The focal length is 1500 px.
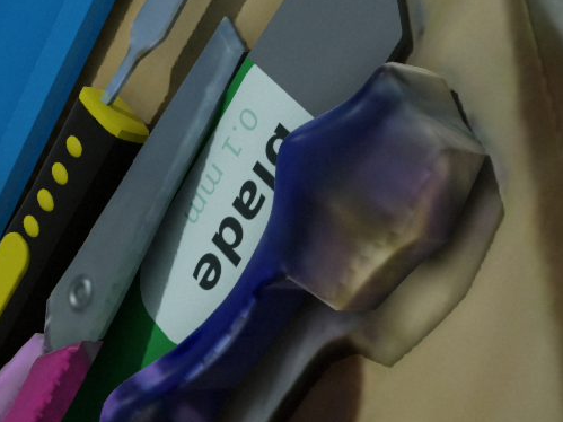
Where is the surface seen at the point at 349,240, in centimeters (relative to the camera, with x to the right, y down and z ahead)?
(0.9, 0.4, 20.6)

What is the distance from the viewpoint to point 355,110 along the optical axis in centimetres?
20.5

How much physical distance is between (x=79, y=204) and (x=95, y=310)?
2.1 centimetres

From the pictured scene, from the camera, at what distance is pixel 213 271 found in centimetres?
24.0

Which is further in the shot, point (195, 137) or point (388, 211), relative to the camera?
point (195, 137)

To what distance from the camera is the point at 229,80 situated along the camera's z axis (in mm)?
243

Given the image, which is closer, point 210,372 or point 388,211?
point 388,211

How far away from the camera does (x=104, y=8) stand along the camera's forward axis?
26.8 cm

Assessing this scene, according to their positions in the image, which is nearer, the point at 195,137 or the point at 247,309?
the point at 247,309

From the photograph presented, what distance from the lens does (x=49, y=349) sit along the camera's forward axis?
9.87 inches

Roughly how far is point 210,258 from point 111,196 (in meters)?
0.028

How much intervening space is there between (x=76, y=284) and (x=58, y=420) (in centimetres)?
2.3

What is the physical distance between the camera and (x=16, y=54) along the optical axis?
0.284 meters

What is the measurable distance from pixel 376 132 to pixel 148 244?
5.6 centimetres

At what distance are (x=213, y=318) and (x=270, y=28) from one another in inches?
1.89

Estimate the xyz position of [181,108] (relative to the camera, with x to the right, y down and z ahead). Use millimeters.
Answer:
(-16, -17, 246)

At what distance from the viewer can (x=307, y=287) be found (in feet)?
0.697

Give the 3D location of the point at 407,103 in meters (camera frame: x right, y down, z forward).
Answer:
(0.017, -0.014, 0.203)

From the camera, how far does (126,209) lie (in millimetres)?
247

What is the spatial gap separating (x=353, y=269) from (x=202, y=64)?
55 millimetres

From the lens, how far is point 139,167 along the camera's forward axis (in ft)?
0.815
